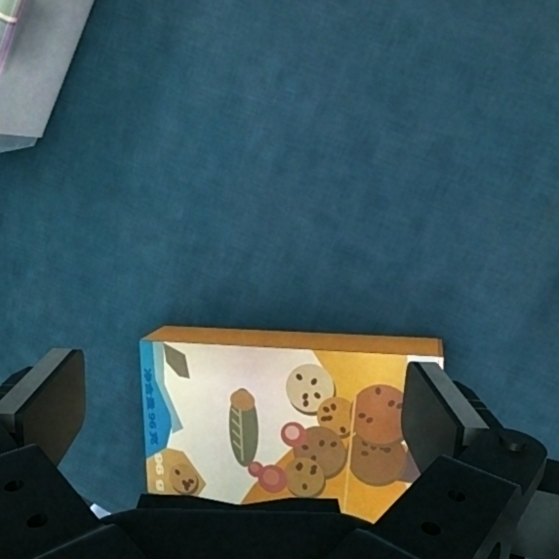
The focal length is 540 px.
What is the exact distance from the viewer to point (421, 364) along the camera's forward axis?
0.140 metres

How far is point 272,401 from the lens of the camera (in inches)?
10.39

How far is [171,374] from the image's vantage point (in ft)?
0.905

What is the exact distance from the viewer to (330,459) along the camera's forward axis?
0.261 metres

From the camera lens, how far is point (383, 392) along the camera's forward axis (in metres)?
0.248

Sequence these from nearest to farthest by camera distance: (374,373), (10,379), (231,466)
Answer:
(10,379), (374,373), (231,466)

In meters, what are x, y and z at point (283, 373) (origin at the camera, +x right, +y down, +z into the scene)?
(0.002, 0.045, 0.260)

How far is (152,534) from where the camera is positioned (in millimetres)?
76

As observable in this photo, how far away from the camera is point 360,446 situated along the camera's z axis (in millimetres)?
256

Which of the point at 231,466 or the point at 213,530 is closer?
the point at 213,530

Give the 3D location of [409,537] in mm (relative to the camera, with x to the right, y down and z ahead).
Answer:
(16, 33, 69)

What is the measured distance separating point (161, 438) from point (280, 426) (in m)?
0.066

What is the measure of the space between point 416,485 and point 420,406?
5.5cm

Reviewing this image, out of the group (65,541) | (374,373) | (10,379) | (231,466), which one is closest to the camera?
(65,541)

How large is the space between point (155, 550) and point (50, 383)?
0.059m

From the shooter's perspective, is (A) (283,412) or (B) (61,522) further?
(A) (283,412)

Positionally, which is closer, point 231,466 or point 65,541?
point 65,541

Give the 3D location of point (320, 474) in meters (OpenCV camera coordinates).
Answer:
(0.020, 0.094, 0.264)

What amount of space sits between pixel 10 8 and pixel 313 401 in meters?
0.226

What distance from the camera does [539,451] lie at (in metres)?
0.100

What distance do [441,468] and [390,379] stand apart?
165mm

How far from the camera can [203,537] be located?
0.248 ft

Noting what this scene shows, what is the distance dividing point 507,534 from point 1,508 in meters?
0.071
